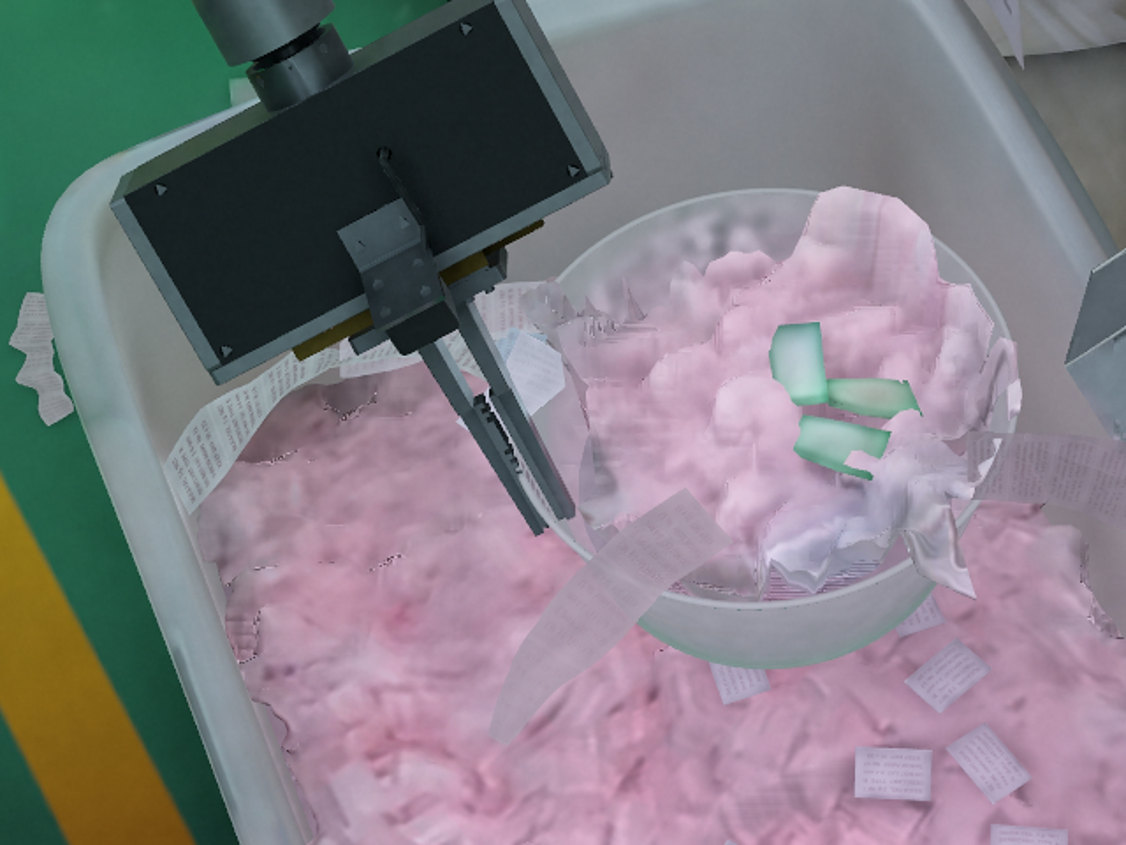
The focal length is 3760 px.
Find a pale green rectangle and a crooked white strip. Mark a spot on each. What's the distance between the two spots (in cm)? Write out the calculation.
Pale green rectangle: pixel (878, 391), depth ≈ 139.6 cm
Crooked white strip: pixel (23, 340), depth ≈ 188.1 cm
Offset in the image plane ≈ 38.8 cm
Depth offset = 188.1 − 139.6 = 48.5 cm
Total distance = √(offset in the image plane² + depth offset²) = √(38.8² + 48.5²) = 62.1 cm
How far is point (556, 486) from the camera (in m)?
1.377
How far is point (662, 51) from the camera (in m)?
1.608
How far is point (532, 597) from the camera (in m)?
1.565
